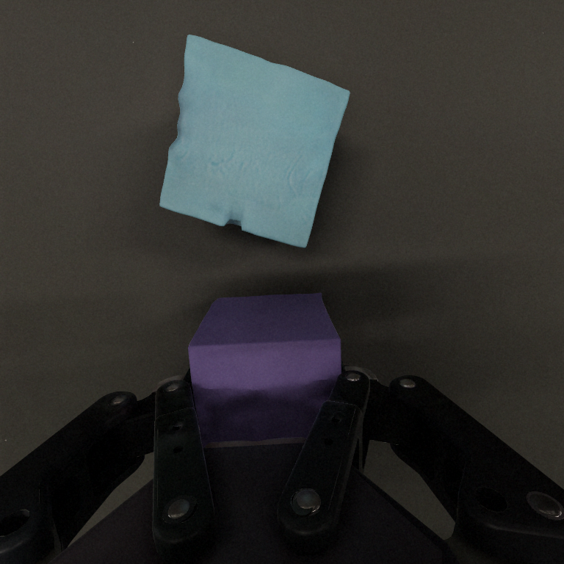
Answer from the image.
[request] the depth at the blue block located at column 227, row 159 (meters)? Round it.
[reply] Approximately 0.11 m.
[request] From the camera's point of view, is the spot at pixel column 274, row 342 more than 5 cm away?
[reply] Yep
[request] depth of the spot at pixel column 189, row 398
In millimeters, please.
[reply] Roughly 108 mm from the viewpoint.
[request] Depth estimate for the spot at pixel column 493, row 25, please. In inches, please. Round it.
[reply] I'd say 6 in.
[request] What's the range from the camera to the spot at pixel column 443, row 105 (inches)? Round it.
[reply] I'd estimate 6 in.
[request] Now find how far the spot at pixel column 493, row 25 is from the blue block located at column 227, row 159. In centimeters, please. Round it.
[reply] About 16 cm.
